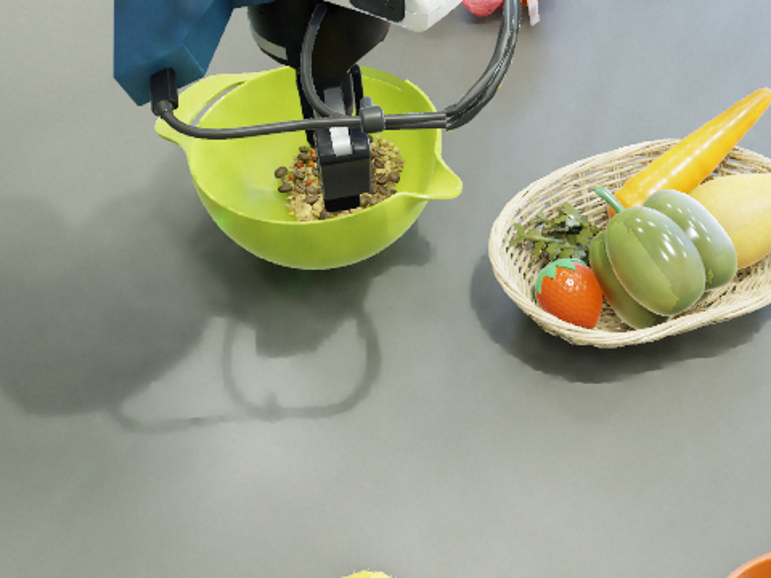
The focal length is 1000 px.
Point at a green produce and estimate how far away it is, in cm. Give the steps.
Position in the image: (633, 273)
Endpoints: (589, 256), (737, 262)
Span in pixels = √((737 − 589)² + (262 − 256)²) = 148 px
Physical span ≈ 9.3 cm
Depth = focal length × physical span / span in pixels = 1000 × 9.3 / 148 = 62.8 cm
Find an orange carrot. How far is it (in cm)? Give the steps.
Position in the image: (718, 135)
Endpoints: (687, 136), (713, 171)
Span in pixels = √((713 − 687)² + (171 − 136)²) = 44 px
Physical span ≈ 3.0 cm
Depth = focal length × physical span / span in pixels = 1000 × 3.0 / 44 = 68.2 cm
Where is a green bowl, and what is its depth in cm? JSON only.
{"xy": [270, 232], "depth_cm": 68.2}
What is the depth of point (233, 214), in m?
0.688
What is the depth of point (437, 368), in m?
0.697
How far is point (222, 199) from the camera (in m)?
0.776
